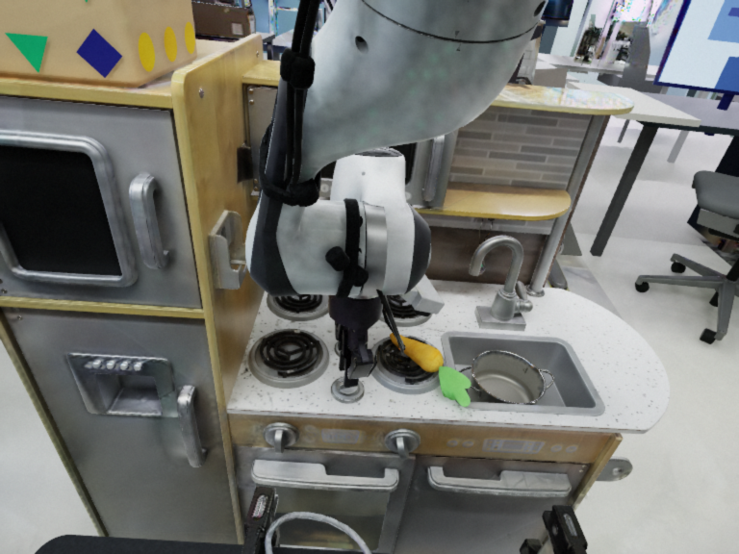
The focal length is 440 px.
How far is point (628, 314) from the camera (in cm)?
194.1
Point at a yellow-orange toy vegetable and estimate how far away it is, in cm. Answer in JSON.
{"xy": [424, 355], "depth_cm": 71.5}
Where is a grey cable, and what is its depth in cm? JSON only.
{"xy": [363, 544], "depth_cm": 35.7}
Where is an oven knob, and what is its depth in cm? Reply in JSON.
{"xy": [406, 440], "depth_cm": 68.9}
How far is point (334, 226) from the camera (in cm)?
40.7
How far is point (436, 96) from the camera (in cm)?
23.8
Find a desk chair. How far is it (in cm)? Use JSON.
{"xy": [726, 290], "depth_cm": 190.2}
